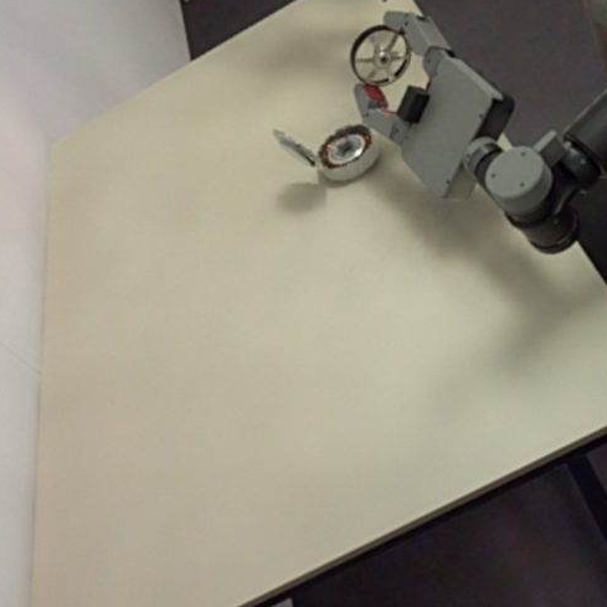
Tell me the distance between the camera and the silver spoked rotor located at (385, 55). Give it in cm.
116.6

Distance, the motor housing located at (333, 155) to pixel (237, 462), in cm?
49.3

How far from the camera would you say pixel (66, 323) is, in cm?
140.9

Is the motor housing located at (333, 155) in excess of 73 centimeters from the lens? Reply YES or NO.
YES.

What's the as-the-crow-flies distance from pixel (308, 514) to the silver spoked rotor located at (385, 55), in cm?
61.6

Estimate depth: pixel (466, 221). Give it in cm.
111.4

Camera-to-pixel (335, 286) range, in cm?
115.9

